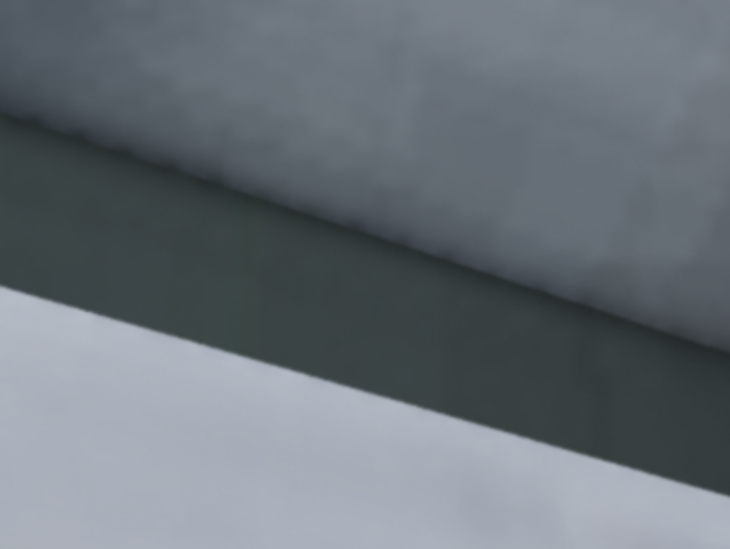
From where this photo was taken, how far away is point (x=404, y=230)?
Point (x=404, y=230) is at a depth of 61.6 cm.
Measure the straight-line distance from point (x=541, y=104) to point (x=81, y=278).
Measured point to point, point (x=541, y=104) and point (x=81, y=278) are 16.3 cm apart.
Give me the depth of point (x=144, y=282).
Relative to the camera, point (x=144, y=282) sits at a depth of 56.0 cm.
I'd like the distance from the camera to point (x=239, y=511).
The camera depth at point (x=239, y=511) is 27.7 cm.
